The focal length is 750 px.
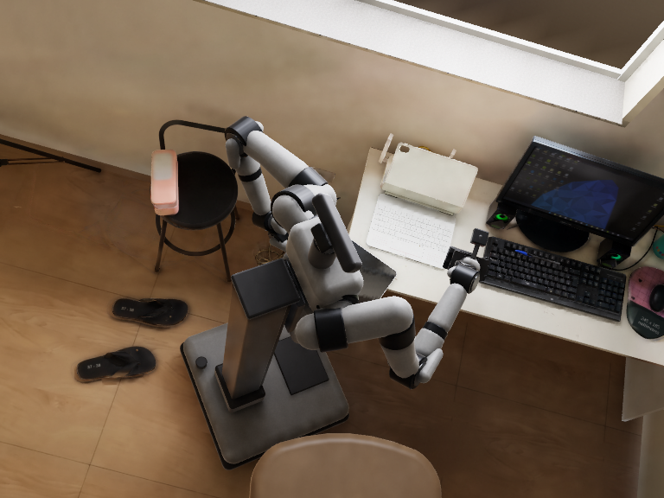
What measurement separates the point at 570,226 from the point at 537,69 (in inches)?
21.24

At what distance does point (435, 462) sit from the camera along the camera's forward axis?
282.5 cm

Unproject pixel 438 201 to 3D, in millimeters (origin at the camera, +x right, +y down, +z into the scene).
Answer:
(327, -144, 2291)

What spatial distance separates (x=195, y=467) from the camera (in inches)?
105.51

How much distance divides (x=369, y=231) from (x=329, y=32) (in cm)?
59.5

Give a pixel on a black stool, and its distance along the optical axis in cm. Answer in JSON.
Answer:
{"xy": [204, 175], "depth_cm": 256.0}

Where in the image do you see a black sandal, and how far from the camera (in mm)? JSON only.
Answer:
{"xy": [158, 315], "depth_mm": 2849}

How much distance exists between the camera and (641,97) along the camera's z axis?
2.01 m

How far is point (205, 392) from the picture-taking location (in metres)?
2.60

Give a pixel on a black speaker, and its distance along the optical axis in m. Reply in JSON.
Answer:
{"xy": [611, 255], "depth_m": 2.321}

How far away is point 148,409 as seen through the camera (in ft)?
8.95

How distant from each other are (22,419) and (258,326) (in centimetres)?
134.2

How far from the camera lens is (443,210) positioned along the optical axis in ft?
7.64

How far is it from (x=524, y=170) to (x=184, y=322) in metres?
1.42

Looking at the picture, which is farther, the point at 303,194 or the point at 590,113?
the point at 590,113

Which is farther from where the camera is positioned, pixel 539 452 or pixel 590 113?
pixel 539 452

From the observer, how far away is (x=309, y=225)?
1671 mm

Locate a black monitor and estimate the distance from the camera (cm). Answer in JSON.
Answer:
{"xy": [563, 193], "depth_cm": 218.9}

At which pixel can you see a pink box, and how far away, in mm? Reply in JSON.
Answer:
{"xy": [160, 199], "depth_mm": 2413}

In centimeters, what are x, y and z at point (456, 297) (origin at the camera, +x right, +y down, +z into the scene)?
(31.6, 12.4, 190.6)

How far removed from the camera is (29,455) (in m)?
2.61

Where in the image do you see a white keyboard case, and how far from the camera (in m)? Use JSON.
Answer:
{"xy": [429, 227], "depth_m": 2.308}

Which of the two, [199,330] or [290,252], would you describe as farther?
[199,330]
